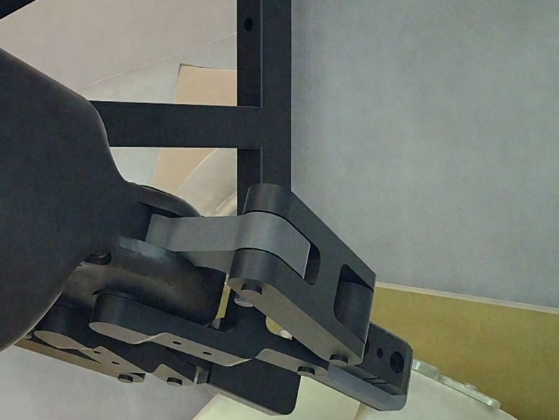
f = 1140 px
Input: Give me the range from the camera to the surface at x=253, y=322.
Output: ~304 millimetres
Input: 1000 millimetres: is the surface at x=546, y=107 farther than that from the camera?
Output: no
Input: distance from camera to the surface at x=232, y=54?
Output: ~1637 millimetres
